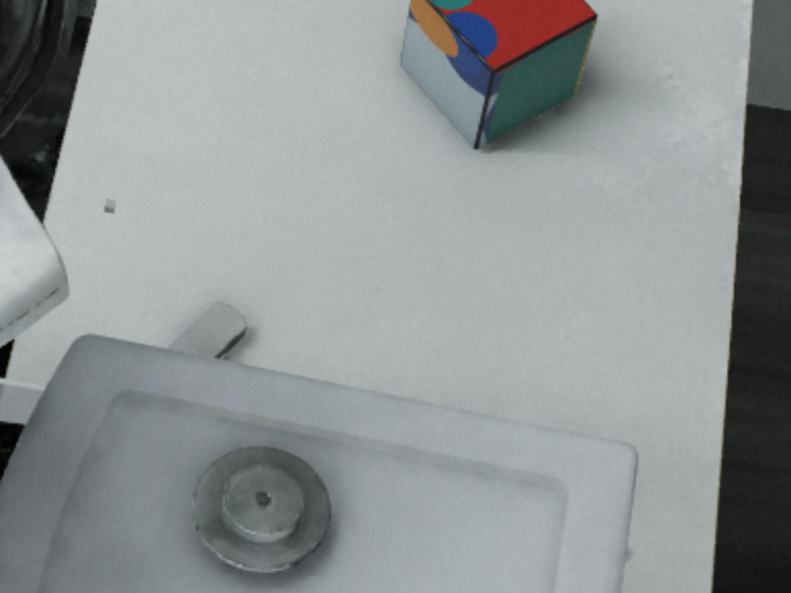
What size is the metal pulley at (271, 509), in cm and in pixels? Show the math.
Actual size ≈ 4.4 cm
Endpoints: (192, 509), (331, 509)
Size in the image = 331 − 192 = 139 px
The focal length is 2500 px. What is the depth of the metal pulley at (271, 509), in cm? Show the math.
Distance from the camera = focal length × actual size ÷ size in the image = 2500 × 4.4 ÷ 139 = 79.1 cm
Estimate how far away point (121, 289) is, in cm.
105.9
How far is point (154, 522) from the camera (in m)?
0.808
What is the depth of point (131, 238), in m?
1.072
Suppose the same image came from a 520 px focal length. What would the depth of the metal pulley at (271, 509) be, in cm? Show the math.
Distance from the camera = focal length × actual size ÷ size in the image = 520 × 4.4 ÷ 139 = 16.5 cm
